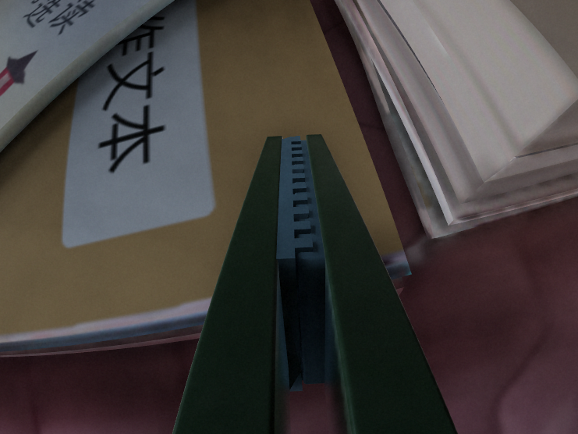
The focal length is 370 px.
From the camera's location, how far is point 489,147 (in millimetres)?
79

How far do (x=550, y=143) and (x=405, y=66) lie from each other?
0.058m

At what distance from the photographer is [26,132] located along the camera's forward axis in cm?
12.2

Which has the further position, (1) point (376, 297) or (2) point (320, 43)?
(2) point (320, 43)

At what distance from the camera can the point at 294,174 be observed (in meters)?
0.060

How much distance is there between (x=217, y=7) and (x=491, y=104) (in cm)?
11.9

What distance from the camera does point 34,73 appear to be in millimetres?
120

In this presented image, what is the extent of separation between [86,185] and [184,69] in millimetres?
55

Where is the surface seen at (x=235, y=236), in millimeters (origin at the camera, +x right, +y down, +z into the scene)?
(-6, 2, 44)

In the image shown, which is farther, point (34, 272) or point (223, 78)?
point (223, 78)

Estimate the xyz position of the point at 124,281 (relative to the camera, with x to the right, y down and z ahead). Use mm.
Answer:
(-47, 18, 99)

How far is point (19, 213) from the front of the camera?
0.357ft

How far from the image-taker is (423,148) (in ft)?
0.366

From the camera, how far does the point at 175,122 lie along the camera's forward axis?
118 mm

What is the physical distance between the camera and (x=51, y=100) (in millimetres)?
124

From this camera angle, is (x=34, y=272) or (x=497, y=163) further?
(x=34, y=272)

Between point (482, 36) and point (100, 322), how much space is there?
0.122m

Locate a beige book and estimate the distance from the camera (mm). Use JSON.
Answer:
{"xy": [491, 154], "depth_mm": 79}
